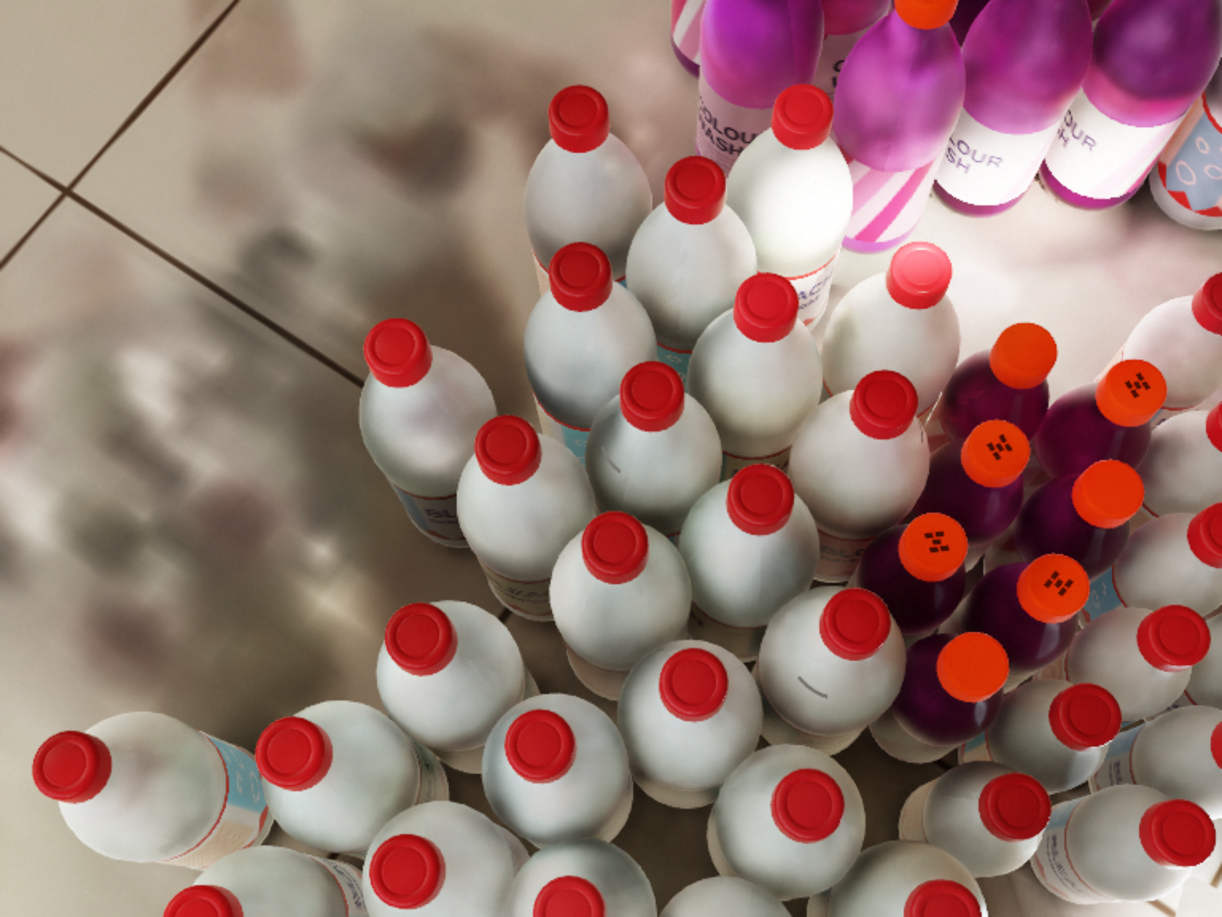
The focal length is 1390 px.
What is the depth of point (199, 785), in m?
0.65
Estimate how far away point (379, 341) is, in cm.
62.1
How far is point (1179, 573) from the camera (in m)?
0.67
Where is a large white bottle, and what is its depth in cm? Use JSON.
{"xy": [681, 702], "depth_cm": 57.0}
